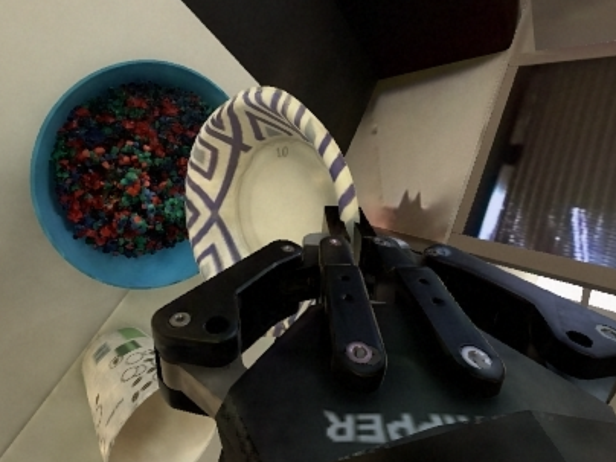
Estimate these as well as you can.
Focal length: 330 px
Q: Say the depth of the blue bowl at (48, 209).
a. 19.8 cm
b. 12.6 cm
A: a.
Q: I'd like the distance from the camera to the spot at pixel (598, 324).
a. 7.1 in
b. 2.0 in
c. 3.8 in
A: c.
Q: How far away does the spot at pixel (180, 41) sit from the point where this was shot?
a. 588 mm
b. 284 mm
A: b.
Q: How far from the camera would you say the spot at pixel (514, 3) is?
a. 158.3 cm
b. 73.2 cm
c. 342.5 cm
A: b.
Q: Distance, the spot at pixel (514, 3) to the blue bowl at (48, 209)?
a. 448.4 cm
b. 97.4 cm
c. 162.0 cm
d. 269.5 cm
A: b.
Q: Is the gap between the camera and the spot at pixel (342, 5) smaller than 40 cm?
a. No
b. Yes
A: a.
